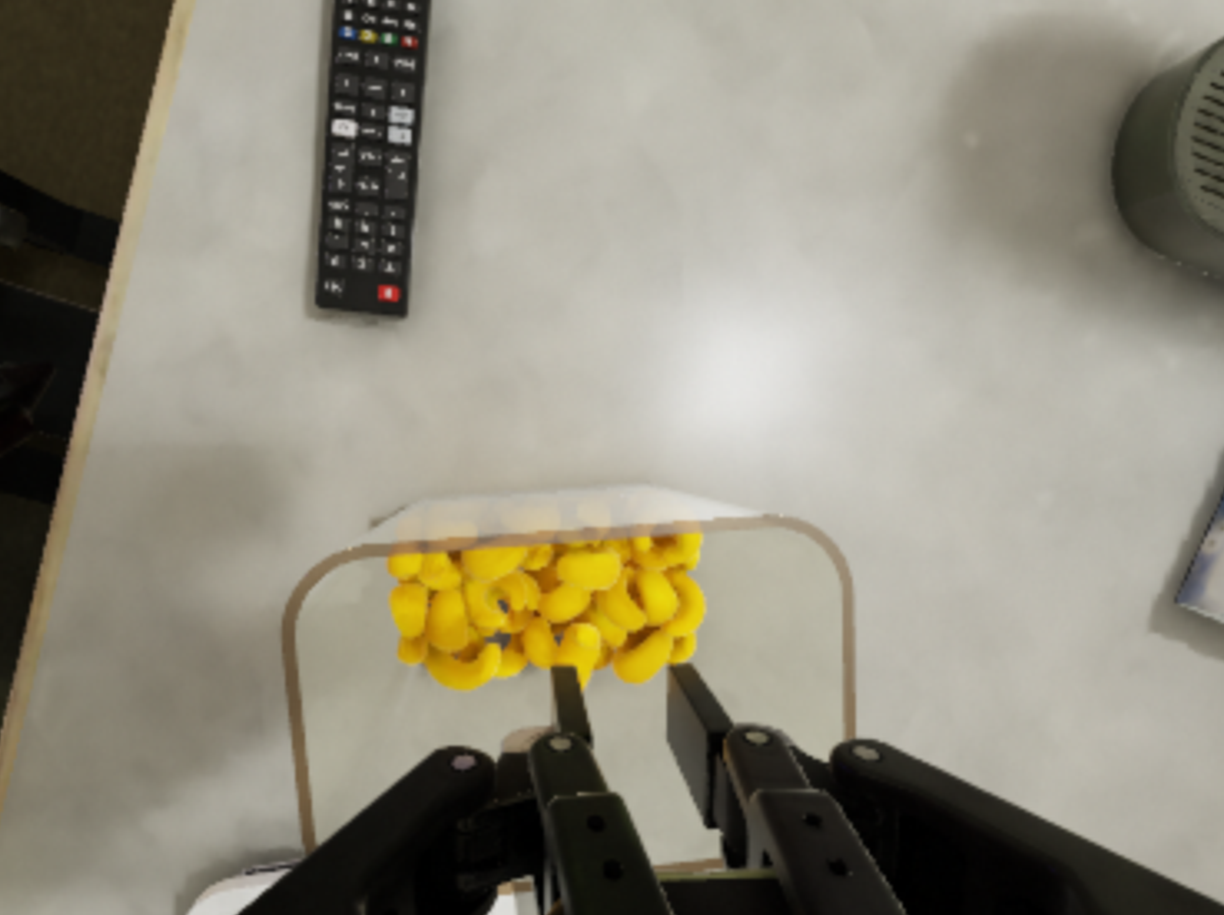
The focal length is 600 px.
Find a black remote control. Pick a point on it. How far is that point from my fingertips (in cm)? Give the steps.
Where the fingertips would meet: at (625, 701), depth ≈ 16.1 cm
Black remote control: at (389, 38), depth ≈ 26.5 cm
Forward = object depth - fingertip depth = 26.5 - 16.1 = 10.4 cm
Right of the fingertips ≈ -9.1 cm
Down from the fingertips ≈ -25.4 cm
Total distance = sqrt(forward^2 + right^2 + down^2) = sqrt(10.4^2 + (-9.1)^2 + (-25.4)^2) = 28.9 cm
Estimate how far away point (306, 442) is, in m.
0.300
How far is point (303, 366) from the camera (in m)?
0.297
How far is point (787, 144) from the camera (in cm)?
30.7
